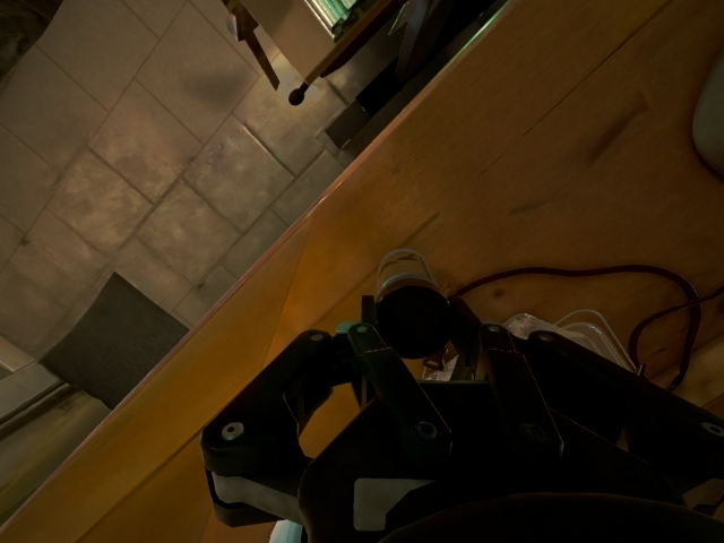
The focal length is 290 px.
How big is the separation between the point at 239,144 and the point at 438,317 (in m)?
1.163

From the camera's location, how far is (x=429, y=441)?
0.066 meters

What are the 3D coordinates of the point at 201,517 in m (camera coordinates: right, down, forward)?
(-0.212, 0.325, 0.386)

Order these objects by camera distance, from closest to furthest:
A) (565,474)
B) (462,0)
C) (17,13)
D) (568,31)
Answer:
(565,474), (568,31), (462,0), (17,13)

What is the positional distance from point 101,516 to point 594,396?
0.581 metres

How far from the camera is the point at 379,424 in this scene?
78 millimetres

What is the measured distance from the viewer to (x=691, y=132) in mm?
252

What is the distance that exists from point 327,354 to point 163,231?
1341mm

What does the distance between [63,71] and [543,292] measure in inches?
62.92

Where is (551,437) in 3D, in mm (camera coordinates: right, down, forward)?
(44, 38, 67)

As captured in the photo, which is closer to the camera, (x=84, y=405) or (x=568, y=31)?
(x=568, y=31)

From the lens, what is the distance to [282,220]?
1.161m

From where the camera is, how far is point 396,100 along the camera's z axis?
1034 millimetres

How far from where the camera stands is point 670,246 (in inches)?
11.07

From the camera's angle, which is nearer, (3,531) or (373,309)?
(373,309)

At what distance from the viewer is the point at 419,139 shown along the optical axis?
0.827 feet

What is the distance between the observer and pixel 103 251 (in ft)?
3.966
